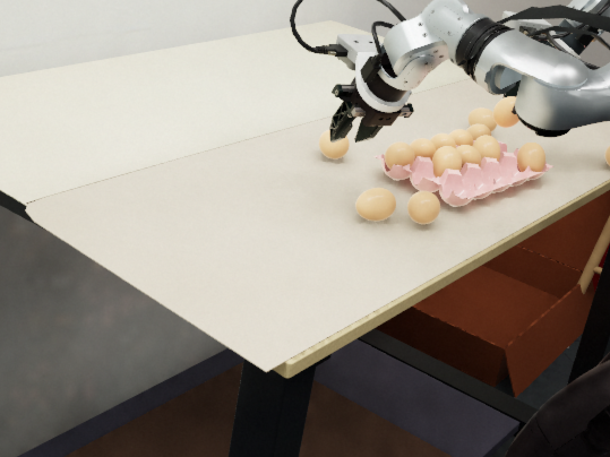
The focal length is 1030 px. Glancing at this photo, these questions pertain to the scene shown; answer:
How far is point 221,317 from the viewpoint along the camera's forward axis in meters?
0.956

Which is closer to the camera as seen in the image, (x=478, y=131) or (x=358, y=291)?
(x=358, y=291)

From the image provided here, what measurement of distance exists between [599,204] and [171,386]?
1.455 metres

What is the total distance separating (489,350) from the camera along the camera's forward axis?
8.045 feet

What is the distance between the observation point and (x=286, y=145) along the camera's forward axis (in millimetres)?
1407

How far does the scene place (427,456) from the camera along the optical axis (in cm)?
187.5

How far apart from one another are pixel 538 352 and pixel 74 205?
170.0 centimetres

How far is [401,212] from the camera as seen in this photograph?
1.256m

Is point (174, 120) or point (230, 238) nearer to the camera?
point (230, 238)

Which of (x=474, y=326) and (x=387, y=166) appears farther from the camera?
(x=474, y=326)

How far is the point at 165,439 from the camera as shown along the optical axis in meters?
1.802

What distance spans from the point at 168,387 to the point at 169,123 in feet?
2.312

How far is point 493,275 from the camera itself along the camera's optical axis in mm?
3035

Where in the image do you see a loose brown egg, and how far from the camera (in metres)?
[379, 198], 1.195 metres

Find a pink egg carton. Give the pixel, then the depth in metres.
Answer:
[484,183], 1.377 metres

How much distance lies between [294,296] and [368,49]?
0.326m

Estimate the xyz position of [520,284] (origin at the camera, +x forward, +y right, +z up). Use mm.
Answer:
(3007, 630, -164)

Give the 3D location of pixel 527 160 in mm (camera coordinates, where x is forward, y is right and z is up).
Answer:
(1411, 308, 94)

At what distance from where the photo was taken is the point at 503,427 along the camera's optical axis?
2011 mm
